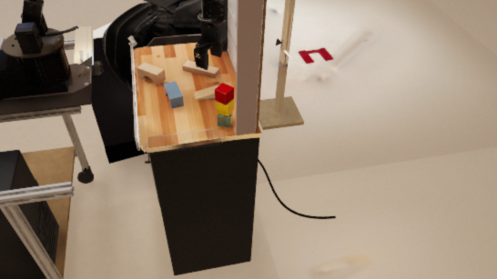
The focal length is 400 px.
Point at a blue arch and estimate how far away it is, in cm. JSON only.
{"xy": [177, 100], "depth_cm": 90.2}
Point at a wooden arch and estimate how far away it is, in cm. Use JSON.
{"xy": [154, 75], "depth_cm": 96.0}
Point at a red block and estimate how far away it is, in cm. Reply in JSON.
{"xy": [224, 91], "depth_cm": 82.1}
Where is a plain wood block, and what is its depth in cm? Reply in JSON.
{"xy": [209, 73], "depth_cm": 99.4}
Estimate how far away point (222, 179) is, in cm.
94.7
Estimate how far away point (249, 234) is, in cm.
113.9
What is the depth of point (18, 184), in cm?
86.7
